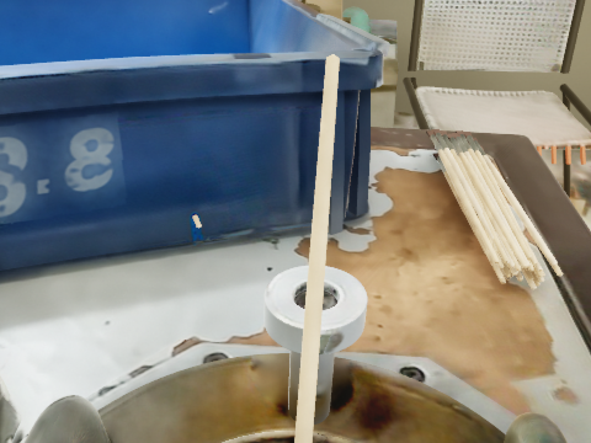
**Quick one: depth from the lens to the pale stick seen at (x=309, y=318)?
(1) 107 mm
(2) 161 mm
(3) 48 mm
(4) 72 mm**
(2) 161 mm

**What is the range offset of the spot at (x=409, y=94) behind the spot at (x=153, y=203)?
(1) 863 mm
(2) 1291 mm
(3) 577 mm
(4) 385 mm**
(2) 1291 mm

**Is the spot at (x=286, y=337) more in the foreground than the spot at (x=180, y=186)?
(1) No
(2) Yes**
(2) Yes

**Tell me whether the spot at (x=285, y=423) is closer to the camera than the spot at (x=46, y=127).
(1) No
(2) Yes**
(2) Yes

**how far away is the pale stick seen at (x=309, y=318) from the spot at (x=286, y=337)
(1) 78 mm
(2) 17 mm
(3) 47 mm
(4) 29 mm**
(3) 47 mm

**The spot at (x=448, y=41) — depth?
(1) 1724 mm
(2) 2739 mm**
(1) 1724 mm

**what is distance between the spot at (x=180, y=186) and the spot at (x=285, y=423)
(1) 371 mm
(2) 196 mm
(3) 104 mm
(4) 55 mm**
(2) 196 mm

